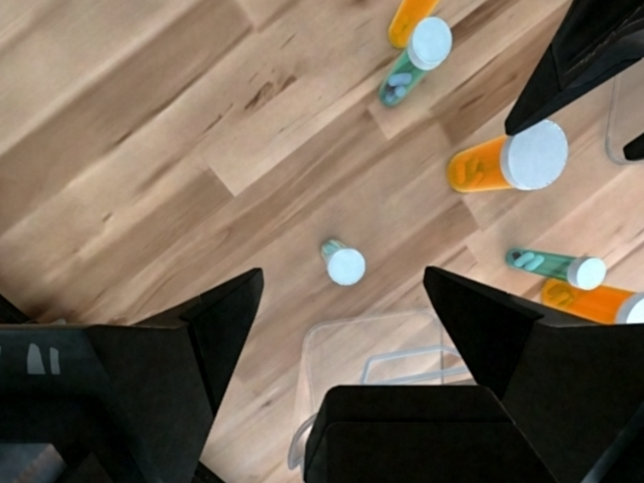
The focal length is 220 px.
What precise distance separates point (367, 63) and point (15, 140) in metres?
0.291

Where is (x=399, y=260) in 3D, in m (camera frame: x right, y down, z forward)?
(0.078, 0.019, 0.219)

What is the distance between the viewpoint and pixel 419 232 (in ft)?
0.715

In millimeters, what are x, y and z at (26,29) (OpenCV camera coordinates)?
(-219, -158, 161)

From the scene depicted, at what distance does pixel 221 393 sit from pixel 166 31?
0.254 metres

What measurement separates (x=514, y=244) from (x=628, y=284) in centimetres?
16.3

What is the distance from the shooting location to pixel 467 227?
223 mm

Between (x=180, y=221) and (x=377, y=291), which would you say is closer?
(x=180, y=221)

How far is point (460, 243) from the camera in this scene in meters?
0.225

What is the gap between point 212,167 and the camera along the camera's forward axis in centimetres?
18.8

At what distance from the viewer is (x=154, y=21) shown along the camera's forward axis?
17.0cm

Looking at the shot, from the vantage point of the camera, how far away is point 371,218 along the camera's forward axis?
0.210 meters

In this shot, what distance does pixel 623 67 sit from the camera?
0.079 meters

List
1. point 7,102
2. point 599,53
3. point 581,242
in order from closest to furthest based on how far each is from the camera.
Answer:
point 599,53
point 7,102
point 581,242

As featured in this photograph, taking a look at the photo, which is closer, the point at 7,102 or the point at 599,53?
the point at 599,53

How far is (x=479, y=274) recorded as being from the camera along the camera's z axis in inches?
9.13

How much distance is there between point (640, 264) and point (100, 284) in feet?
1.869

